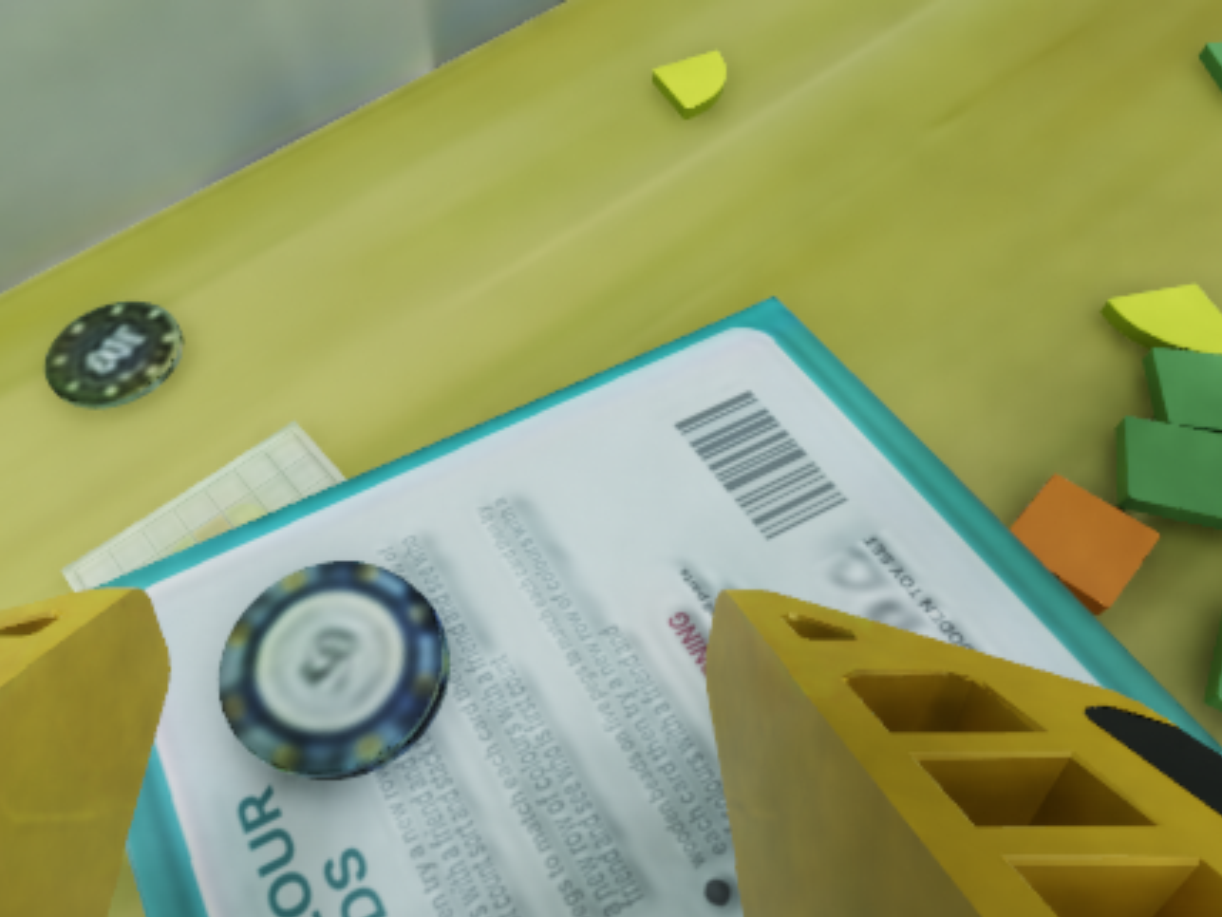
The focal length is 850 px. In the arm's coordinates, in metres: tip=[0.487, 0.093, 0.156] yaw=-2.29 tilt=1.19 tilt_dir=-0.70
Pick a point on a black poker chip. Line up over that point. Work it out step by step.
Black poker chip: at (129, 346)
Spot straight below the gripper: (481, 766)
Offset right in the image ≈ -0.109 m
Offset up in the image ≈ 0.133 m
Image right, in the arm's axes = (cos(yaw), sin(yaw)) = (cos(-2.29), sin(-2.29)) = (-0.659, -0.752)
Image up, in the arm's axes = (-sin(yaw), cos(yaw)) = (0.752, -0.659)
Move = offset right · image right + offset up · image up = -0.109 · (-0.659, -0.752) + 0.133 · (0.752, -0.659) = (0.172, -0.006) m
New position = tip + move = (0.487, 0.093) + (0.172, -0.006) = (0.659, 0.087) m
Length of the move = √(0.172² + (-0.006)²) = 0.172 m
Lined up before the move (within 0.02 m)? 0.172 ≥ 0.02, so no
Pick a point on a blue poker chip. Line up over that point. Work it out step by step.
Blue poker chip: at (306, 659)
Spot straight below the gripper: (481, 766)
Offset right in the image ≈ -0.031 m
Offset up in the image ≈ 0.017 m
Image right, in the arm's axes = (cos(yaw), sin(yaw)) = (cos(-2.29), sin(-2.29)) = (-0.659, -0.752)
Image up, in the arm's axes = (-sin(yaw), cos(yaw)) = (0.752, -0.659)
Move = offset right · image right + offset up · image up = -0.031 · (-0.659, -0.752) + 0.017 · (0.752, -0.659) = (0.033, 0.012) m
New position = tip + move = (0.487, 0.093) + (0.033, 0.012) = (0.520, 0.105) m
Length of the move = √(0.033² + 0.012²) = 0.035 m
Lined up before the move (within 0.02 m)? 0.035 ≥ 0.02, so no
